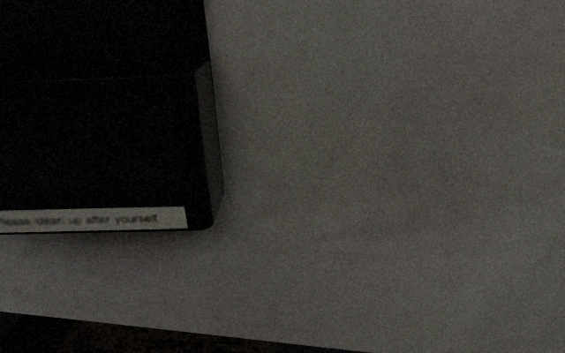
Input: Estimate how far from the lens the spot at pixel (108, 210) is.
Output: 192 millimeters.
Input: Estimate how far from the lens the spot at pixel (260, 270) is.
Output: 254 millimeters.
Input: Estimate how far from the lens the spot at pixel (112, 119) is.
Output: 173 millimeters.
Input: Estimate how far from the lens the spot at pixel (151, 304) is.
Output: 268 millimeters.
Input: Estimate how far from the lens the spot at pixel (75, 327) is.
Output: 1300 millimeters.
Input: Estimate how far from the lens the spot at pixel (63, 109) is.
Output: 172 millimeters.
